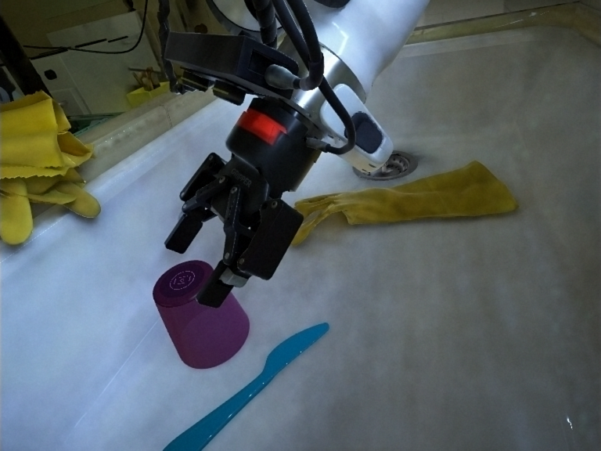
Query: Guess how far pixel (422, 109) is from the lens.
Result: 609 millimetres
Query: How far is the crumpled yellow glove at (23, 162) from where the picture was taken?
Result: 250 millimetres
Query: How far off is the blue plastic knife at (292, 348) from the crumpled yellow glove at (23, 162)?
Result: 270 millimetres
